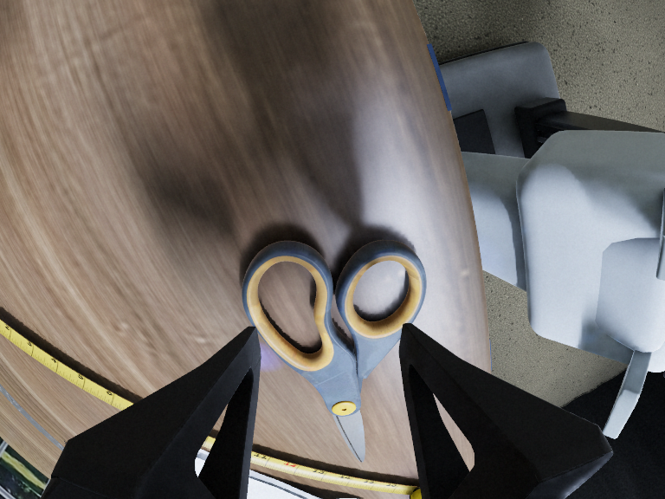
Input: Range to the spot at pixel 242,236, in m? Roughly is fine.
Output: 0.14
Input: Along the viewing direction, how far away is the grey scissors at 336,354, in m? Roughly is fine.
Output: 0.15
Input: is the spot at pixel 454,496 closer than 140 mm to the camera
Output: yes
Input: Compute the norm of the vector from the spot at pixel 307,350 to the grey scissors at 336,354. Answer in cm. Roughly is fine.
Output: 2
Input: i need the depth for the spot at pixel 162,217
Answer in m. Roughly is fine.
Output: 0.13
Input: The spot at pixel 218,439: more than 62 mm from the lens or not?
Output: yes
